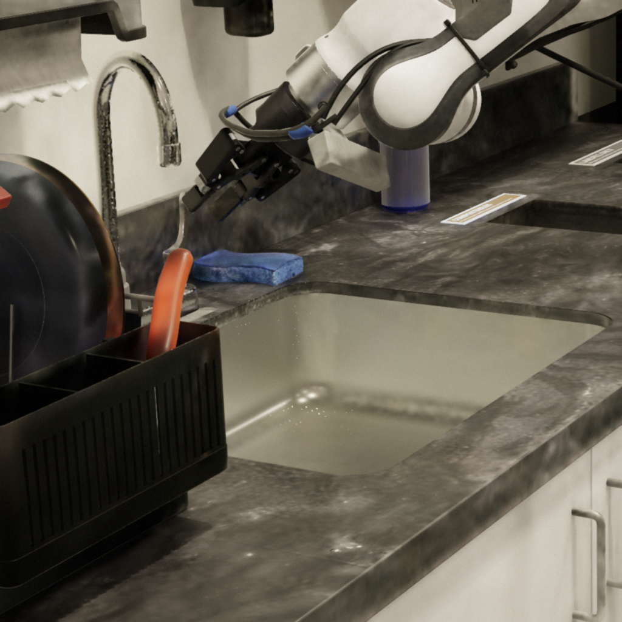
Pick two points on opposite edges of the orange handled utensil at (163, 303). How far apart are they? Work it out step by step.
Actual size ≈ 2.1 cm
Edges: (153, 302), (181, 307)
Size in the image = √((181 - 153)² + (307 - 302)²) = 28 px
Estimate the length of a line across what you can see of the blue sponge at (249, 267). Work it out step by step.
Actual size ≈ 12.5 cm
Edges: (193, 265), (303, 270)
Size in the image = √((303 - 193)² + (270 - 265)²) = 110 px
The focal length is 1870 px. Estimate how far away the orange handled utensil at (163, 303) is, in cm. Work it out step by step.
Depth = focal length × actual size / size in the image = 1870 × 2.1 / 28 = 140.2 cm
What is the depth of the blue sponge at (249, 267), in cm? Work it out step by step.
Depth = focal length × actual size / size in the image = 1870 × 12.5 / 110 = 212.5 cm
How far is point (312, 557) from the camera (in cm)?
135.0
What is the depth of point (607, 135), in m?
2.906
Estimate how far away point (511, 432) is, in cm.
159.4
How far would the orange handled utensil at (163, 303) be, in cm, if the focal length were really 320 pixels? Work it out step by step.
Depth = focal length × actual size / size in the image = 320 × 2.1 / 28 = 24.0 cm
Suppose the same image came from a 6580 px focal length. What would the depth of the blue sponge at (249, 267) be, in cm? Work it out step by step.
Depth = focal length × actual size / size in the image = 6580 × 12.5 / 110 = 747.7 cm
